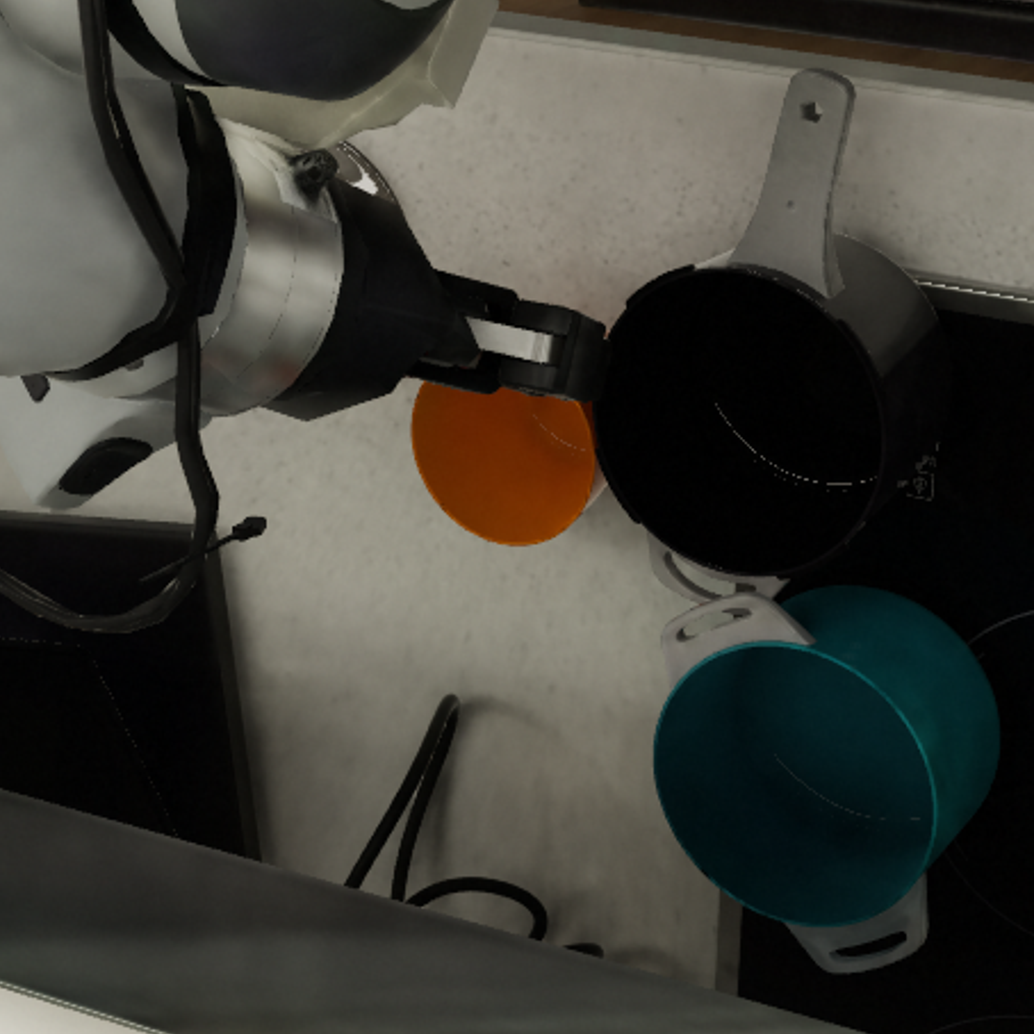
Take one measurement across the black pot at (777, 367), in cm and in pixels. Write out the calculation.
Real size ≈ 11.7 cm
Opposite edges: (671, 270), (927, 459)
Apparent size = √((927 − 671)² + (459 − 270)²) = 318 px
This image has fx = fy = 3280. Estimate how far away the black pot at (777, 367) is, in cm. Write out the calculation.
Distance = focal length × real size ÷ apparent size = 3280 × 11.7 ÷ 318 = 120.7 cm
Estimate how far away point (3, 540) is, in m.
1.437
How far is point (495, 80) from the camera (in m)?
1.254
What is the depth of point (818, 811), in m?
1.281
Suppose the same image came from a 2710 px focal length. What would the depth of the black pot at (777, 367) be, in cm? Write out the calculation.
Distance = focal length × real size ÷ apparent size = 2710 × 11.7 ÷ 318 = 99.7 cm
